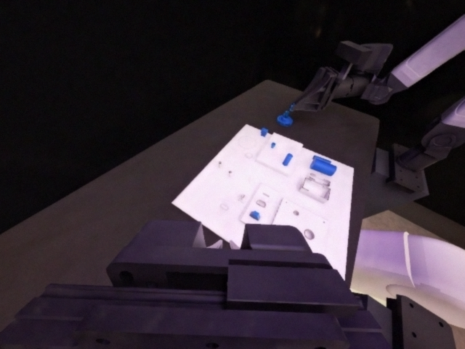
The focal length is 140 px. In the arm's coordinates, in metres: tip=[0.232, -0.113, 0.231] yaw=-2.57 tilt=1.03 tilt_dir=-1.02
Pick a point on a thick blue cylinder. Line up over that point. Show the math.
Thick blue cylinder: pixel (321, 166)
Where the gripper would land: (224, 255)
Offset right in the image ≈ 0.259 m
Offset up in the image ≈ 0.226 m
Image right, in the arm's axes = (cos(yaw), sin(yaw)) = (cos(-2.57), sin(-2.57)) = (-0.841, -0.541)
Image up, in the arm's axes = (-sin(yaw), cos(yaw)) = (0.541, -0.841)
Move = offset right × image right + offset up × image up = 0.259 × (-0.841, -0.541) + 0.226 × (0.541, -0.841) = (-0.096, -0.330) m
Goal = tip + move = (0.232, -0.113) + (-0.096, -0.330) = (0.136, -0.443) m
Length of the move = √((-0.096)² + (-0.330)²) = 0.344 m
Lined up already (within 0.02 m)? 0.344 ≥ 0.02, so no
